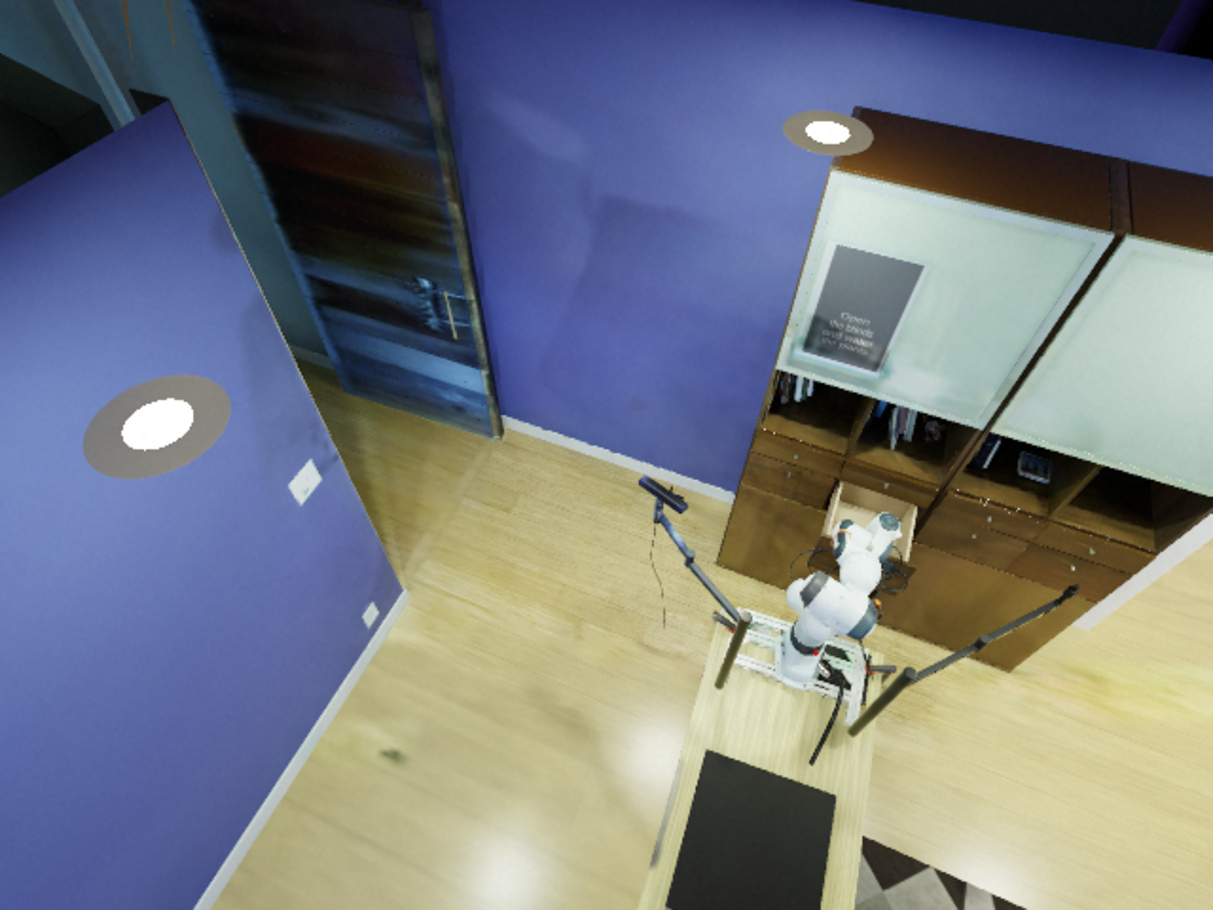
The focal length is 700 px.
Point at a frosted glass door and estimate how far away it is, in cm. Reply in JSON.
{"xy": [982, 287], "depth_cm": 194.0}
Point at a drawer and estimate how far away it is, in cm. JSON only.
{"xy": [783, 478], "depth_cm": 287.3}
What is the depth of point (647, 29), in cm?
217.2
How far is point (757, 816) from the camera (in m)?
2.141
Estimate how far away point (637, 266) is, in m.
2.872
